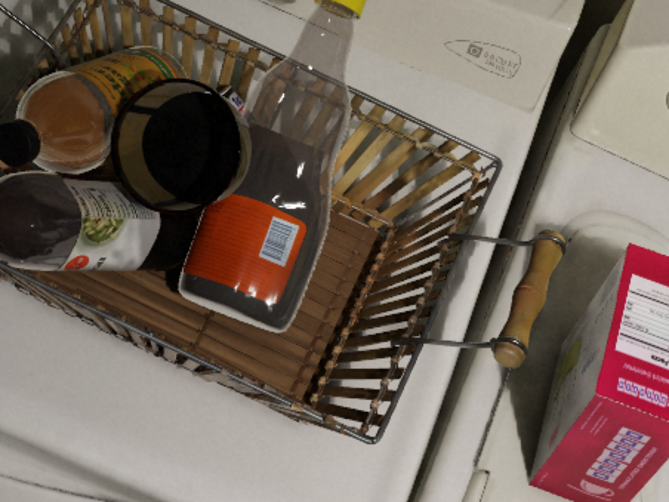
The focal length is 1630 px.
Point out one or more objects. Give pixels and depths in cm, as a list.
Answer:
- big clear bottle [246, 252]: 111.6 cm
- brown wicker basket [299, 370]: 116.0 cm

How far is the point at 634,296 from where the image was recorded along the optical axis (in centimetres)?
107.2

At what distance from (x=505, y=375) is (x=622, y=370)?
0.570 ft

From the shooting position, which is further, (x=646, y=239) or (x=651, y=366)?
(x=646, y=239)

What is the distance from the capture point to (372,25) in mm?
1324

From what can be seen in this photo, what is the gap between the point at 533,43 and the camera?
4.274ft

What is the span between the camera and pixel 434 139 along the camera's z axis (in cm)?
130.1

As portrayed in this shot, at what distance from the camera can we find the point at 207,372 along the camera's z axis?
1105 millimetres

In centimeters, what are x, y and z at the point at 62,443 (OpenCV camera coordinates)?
(-18.5, 13.1, 110.6)

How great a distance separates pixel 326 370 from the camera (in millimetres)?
1155

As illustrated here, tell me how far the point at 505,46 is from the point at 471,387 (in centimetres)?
28.9

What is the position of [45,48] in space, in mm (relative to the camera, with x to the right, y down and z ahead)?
(-202, -142, 1135)

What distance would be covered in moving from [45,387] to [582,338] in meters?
0.373

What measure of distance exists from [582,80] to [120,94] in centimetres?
43.6

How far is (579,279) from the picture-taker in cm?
124.7

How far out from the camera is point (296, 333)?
117.6 centimetres
